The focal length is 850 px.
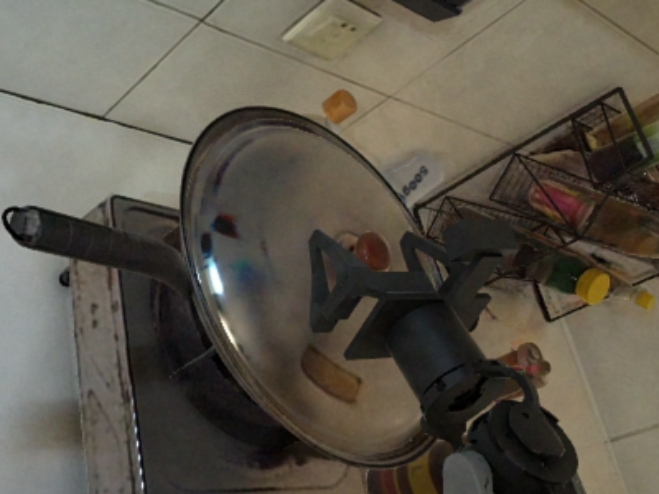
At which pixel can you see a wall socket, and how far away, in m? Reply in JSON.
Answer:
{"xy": [348, 17], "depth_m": 0.958}

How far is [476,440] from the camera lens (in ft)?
1.82

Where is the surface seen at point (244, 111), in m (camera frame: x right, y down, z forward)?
(-0.082, -0.131, 0.809)

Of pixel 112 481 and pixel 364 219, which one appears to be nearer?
pixel 112 481

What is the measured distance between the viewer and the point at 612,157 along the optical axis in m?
1.27

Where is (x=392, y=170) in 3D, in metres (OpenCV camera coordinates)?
(0.096, -0.118, 1.317)

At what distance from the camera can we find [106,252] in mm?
569

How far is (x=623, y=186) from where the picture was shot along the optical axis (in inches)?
52.38

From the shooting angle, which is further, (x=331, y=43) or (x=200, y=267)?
(x=331, y=43)

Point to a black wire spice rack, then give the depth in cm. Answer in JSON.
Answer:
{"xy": [575, 145], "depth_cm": 135.3}

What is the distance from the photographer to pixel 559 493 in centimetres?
53.2

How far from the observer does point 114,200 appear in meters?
0.83

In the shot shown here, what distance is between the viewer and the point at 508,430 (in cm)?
55.0

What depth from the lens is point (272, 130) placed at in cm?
81.6

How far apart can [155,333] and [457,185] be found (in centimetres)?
75.7

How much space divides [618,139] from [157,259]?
2.961 feet

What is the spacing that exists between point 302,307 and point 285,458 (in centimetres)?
20.6

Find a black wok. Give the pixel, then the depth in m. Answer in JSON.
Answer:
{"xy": [40, 231], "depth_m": 0.521}

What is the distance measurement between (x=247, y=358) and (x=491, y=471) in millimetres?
223

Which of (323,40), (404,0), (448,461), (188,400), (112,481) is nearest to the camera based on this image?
(448,461)
